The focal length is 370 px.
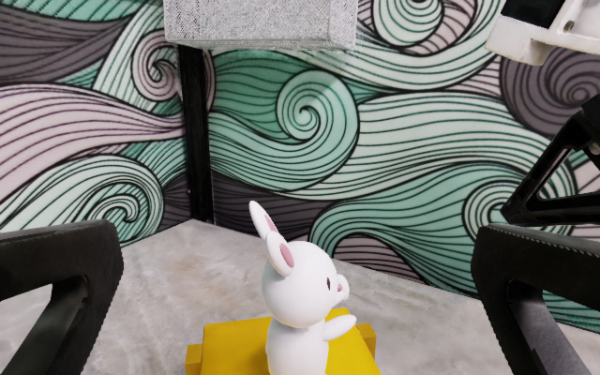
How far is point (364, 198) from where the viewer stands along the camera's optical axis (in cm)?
53.9

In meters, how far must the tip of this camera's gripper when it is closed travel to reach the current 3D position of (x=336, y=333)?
0.102

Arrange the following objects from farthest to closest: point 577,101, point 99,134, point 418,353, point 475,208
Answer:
point 99,134 → point 475,208 → point 577,101 → point 418,353

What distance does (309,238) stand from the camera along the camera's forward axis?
60.5cm

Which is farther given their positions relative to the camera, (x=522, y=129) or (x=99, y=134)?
(x=99, y=134)

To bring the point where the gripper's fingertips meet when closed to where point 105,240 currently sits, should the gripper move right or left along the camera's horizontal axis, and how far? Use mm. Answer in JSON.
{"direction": "left", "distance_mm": 39}

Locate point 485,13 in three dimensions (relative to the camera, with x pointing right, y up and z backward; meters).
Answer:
(0.204, 0.191, -0.409)

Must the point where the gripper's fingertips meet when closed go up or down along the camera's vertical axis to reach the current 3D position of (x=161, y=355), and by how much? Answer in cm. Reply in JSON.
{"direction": "down", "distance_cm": 13.6}

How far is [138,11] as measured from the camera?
21.68 inches

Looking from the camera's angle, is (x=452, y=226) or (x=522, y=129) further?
(x=452, y=226)

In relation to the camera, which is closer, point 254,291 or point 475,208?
point 254,291

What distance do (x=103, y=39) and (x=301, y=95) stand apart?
0.285m

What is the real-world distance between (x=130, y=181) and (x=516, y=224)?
1.760ft

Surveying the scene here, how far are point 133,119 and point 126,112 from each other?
0.65 inches

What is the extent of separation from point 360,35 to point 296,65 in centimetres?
10.4

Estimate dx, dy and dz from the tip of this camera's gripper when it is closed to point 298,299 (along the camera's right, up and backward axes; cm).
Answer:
(0.0, -2.9, -5.8)

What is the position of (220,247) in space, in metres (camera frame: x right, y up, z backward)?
(-0.115, -0.086, -0.537)

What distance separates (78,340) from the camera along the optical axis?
66 mm

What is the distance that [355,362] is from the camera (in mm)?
216

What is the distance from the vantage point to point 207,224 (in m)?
0.617

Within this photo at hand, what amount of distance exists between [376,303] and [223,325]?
210 millimetres

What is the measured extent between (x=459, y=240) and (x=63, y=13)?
1.910ft

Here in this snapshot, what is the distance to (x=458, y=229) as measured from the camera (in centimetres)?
48.0

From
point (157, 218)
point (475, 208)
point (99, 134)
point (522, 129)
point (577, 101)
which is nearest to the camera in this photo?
point (577, 101)

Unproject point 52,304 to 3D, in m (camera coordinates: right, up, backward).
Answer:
(-0.046, -0.022, -0.069)

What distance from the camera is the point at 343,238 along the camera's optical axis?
572 mm

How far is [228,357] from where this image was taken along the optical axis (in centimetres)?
22.0
